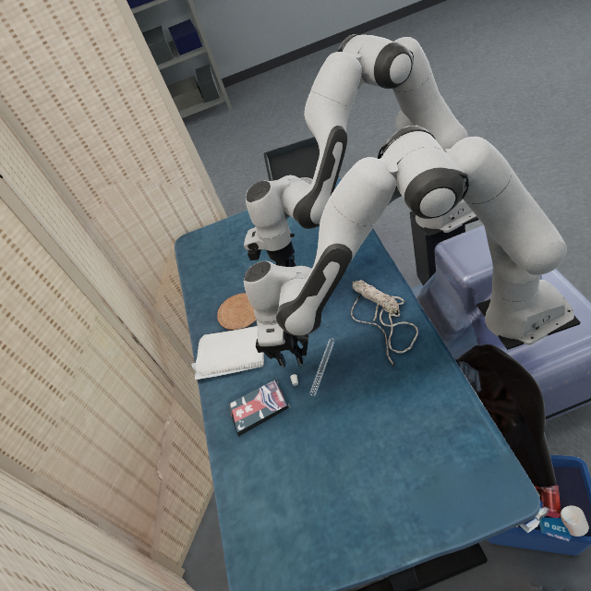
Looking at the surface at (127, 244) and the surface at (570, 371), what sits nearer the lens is the surface at (570, 371).
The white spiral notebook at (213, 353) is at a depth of 5.2 ft.
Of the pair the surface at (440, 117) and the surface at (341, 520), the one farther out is the surface at (440, 117).
